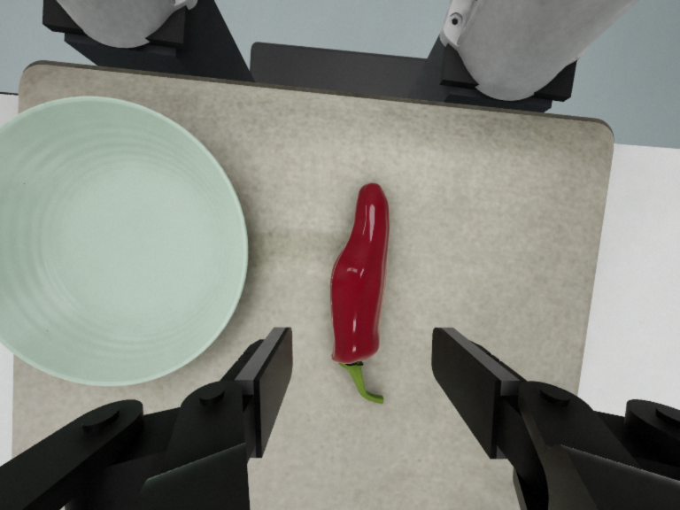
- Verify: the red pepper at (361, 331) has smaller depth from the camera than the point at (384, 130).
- Yep.
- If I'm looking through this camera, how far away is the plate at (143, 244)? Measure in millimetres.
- 176 mm.
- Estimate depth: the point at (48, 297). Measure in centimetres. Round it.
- 17 cm.
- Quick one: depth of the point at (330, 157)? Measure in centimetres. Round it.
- 18 cm.
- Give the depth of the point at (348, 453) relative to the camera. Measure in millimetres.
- 195 mm.
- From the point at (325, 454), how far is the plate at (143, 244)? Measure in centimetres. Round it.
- 23 cm.
